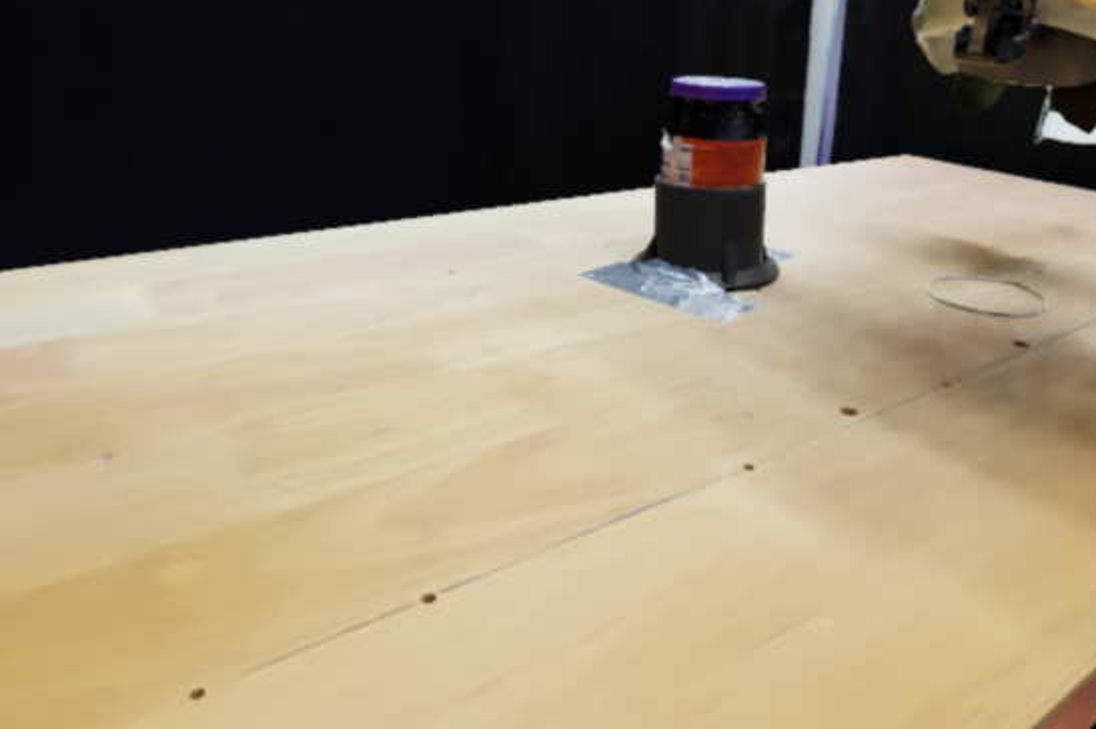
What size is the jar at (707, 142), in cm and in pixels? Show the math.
Physical size ≈ 7.0 cm
Endpoints: (663, 139), (765, 146)
Apparent size = √((765 - 663)² + (146 - 139)²) = 102 px
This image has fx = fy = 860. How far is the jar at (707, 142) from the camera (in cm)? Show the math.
Depth = focal length · physical size / apparent size = 860 · 7.0 / 102 = 59.0 cm
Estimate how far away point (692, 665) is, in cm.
25.3
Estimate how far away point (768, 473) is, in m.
0.359
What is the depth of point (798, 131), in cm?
134.9
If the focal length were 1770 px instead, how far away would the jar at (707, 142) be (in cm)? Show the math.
Depth = focal length · physical size / apparent size = 1770 · 7.0 / 102 = 121.5 cm
